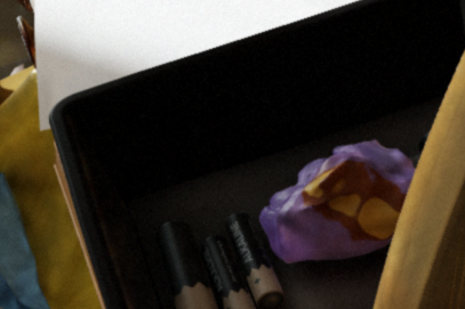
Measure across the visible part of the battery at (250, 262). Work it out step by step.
Actual span ≈ 1.0 cm
Edge pixels: (241, 267), (267, 256)
Span in the image = sqrt((267 - 241)^2 + (267 - 256)^2) = 28 px
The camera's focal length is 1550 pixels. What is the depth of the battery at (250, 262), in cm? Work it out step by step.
Distance = focal length * actual span / span in the image = 1550 * 1.0 / 28 = 55.4 cm
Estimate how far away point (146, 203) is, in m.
0.602
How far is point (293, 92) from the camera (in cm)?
60.3
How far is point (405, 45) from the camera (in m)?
0.604
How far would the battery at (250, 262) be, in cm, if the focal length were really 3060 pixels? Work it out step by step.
Distance = focal length * actual span / span in the image = 3060 * 1.0 / 28 = 109.3 cm
